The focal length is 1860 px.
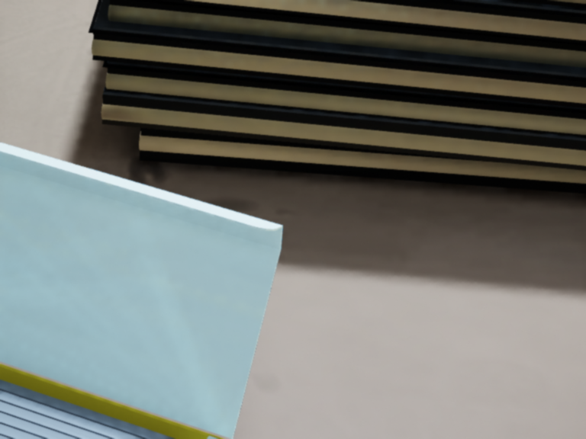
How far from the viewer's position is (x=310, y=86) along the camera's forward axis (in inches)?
23.39

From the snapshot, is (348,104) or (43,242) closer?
(43,242)

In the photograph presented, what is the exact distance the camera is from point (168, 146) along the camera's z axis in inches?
24.14

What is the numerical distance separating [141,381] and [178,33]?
153 millimetres

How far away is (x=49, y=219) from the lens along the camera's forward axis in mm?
475

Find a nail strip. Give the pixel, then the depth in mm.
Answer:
[50,414], 467 mm

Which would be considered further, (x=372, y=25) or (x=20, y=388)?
(x=372, y=25)

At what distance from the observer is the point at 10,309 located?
479 millimetres

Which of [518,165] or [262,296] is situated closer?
[262,296]

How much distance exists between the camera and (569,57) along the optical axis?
1.929ft

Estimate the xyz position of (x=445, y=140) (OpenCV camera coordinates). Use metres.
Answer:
(0.049, -0.026, 0.602)

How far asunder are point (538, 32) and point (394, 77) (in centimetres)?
4.7

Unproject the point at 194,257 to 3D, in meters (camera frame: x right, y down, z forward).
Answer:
(-0.024, 0.010, 0.463)

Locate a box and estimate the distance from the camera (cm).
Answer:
(69, 312), 47.4 cm

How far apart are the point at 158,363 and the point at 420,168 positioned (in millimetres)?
177

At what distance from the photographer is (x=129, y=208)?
0.468m

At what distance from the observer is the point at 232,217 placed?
450mm

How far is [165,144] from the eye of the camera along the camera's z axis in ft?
2.010
